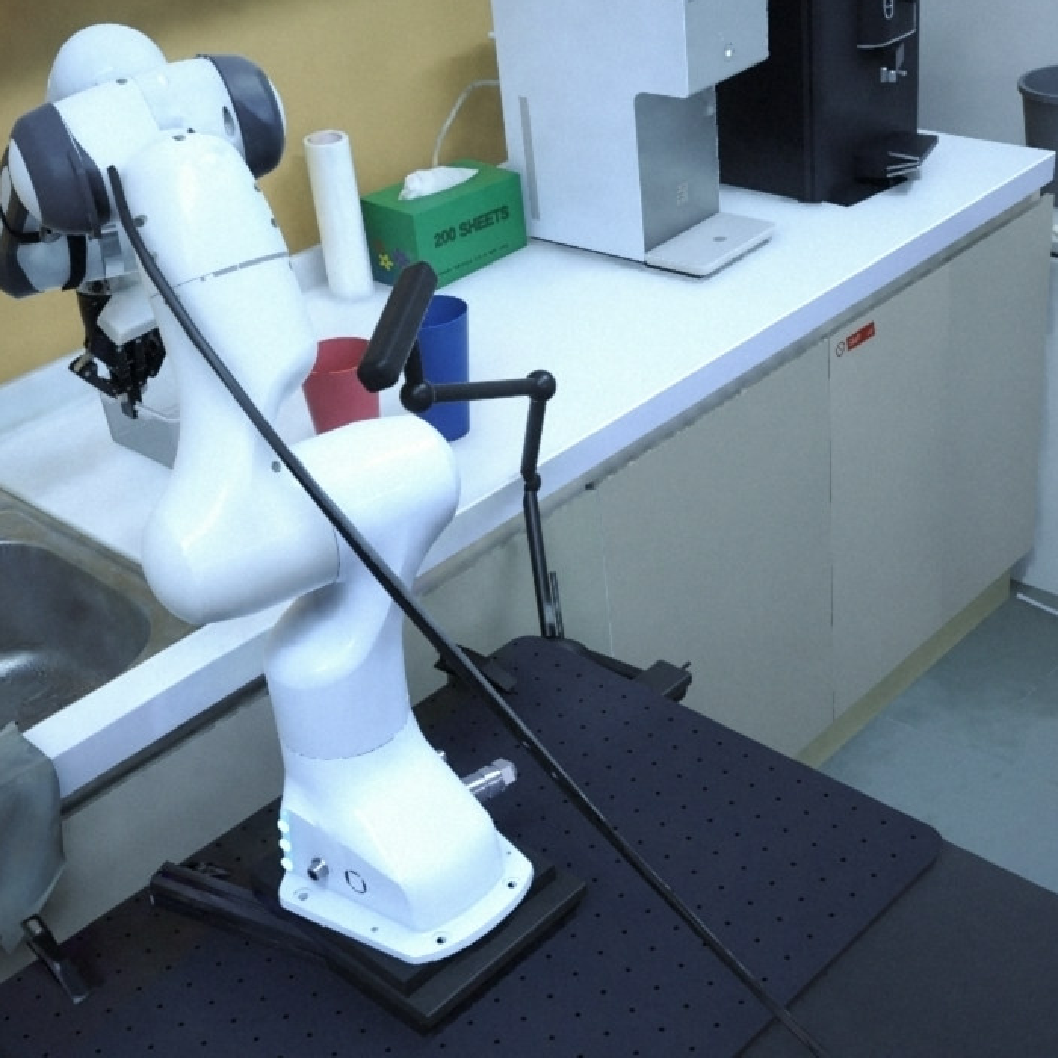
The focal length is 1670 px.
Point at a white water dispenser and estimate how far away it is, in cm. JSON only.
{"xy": [634, 112], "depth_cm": 219.8}
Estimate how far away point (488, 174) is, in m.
2.377
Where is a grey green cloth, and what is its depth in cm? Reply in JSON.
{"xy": [17, 850], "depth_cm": 147.8}
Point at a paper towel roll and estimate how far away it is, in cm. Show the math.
Position in the image: (357, 283)
Opposite edges: (324, 131), (354, 299)
Apparent size = √((354 - 324)² + (299 - 131)²) = 171 px
True size ≈ 23.1 cm
Distance = focal length · true size / apparent size = 1670 · 23.1 / 171 = 225.6 cm
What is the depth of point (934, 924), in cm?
137.9
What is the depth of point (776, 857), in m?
1.446
